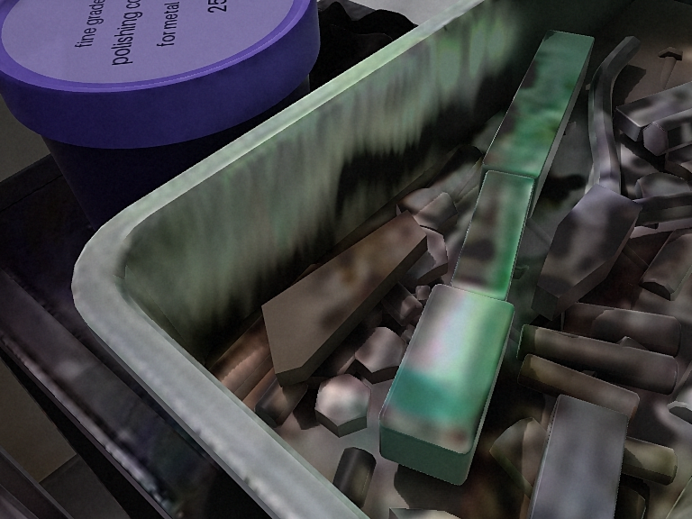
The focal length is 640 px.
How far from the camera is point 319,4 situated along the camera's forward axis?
330mm

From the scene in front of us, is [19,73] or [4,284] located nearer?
[19,73]

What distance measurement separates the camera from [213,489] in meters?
0.16

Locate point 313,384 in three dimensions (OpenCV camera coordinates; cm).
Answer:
(-0.8, 3.0, 15.4)

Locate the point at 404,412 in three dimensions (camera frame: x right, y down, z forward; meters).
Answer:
(0.011, 0.030, 0.125)

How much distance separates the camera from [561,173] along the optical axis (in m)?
0.20

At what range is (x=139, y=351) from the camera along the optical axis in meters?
0.12

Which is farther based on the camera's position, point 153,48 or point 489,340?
point 153,48

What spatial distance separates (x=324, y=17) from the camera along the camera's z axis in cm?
28.3

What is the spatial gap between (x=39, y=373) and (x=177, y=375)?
0.314 feet

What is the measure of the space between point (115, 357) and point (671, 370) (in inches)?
4.79

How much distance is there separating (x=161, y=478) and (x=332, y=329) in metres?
0.06

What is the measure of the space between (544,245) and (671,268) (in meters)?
0.03

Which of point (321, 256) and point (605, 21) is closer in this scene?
point (321, 256)

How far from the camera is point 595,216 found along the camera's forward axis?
6.63 inches

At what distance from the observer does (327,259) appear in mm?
184

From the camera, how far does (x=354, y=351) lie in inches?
6.09
